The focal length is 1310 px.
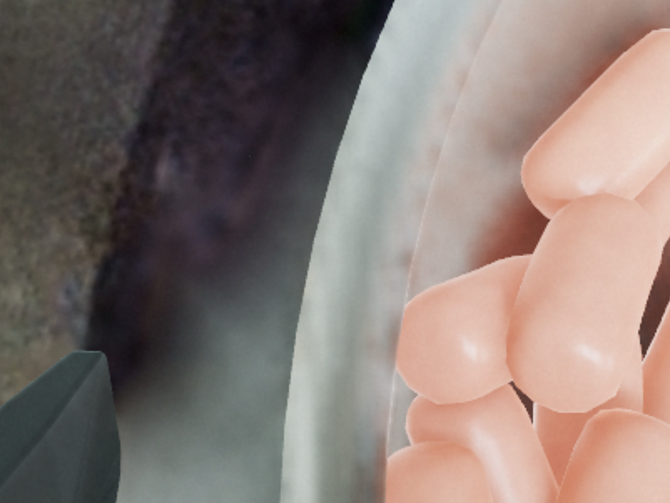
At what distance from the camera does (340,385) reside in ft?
0.388

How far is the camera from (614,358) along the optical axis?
0.190 meters

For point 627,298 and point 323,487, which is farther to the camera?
point 627,298

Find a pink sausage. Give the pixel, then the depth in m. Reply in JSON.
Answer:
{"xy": [620, 116], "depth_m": 0.216}

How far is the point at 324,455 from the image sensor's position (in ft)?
0.383

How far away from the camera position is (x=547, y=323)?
0.191 m

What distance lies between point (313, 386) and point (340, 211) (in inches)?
0.65

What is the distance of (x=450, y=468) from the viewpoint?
19.4 cm

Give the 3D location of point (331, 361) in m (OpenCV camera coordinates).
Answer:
(0.000, 0.010, 0.119)

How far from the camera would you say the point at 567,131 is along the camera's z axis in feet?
0.714

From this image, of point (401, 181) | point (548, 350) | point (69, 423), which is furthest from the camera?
point (548, 350)

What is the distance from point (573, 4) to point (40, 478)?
0.131 meters

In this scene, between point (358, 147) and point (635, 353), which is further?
point (635, 353)

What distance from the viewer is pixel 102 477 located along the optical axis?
115 millimetres

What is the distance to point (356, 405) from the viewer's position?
11.8 cm

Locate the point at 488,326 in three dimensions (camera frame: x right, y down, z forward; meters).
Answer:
(0.023, 0.011, 0.194)

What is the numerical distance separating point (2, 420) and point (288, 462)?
28 mm

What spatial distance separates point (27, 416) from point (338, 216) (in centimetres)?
3.6
